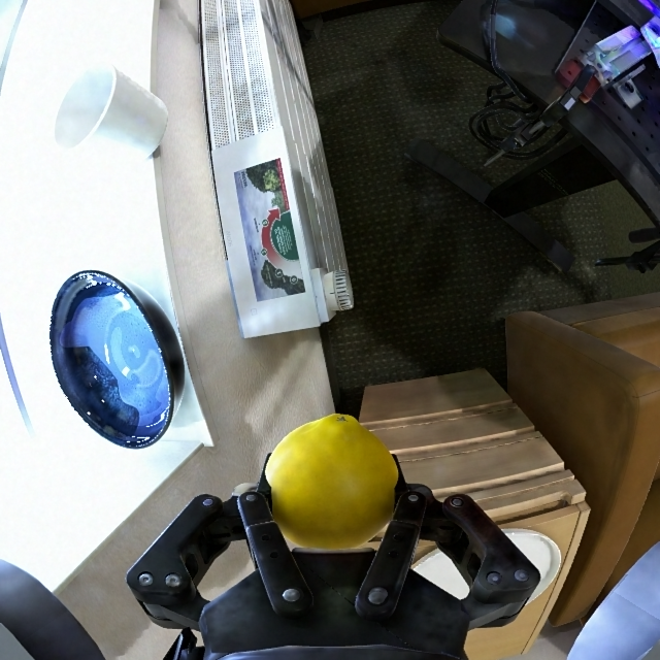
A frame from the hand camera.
Are my finger tips less than 150 mm off from the white mug near <136, 130>?

Nope

If the end effector wanted to touch the blue bowl near <110, 345>, how should it shift along each of its own axes? (in mm)

That's 258 mm left, 30 mm up and 156 mm forward.

I want to know the distance between the gripper fingertips and the dark cord near <492, 36>. (in mm)

roughly 426 mm

